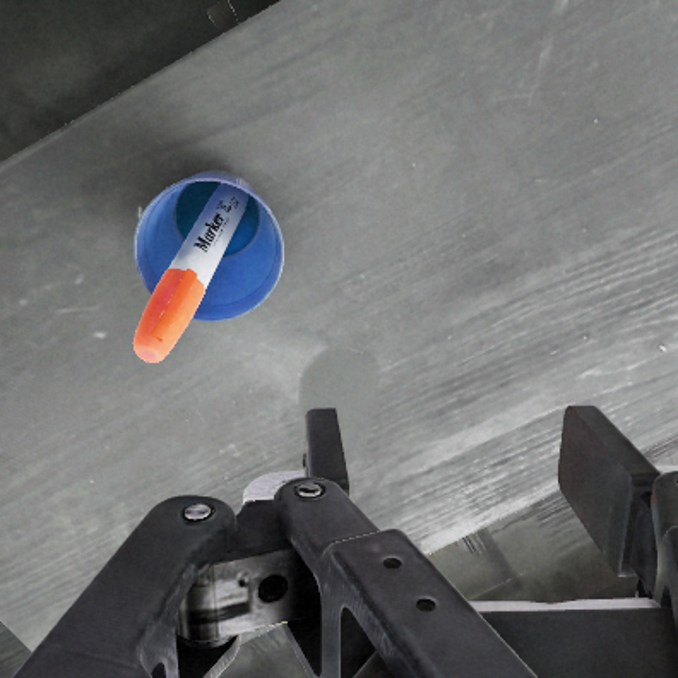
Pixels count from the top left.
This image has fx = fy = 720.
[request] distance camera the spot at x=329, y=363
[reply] It's roughly 48.5 centimetres from the lens.
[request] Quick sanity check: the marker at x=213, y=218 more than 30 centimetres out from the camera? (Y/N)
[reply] Y
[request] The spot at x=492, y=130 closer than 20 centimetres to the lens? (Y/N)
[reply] N
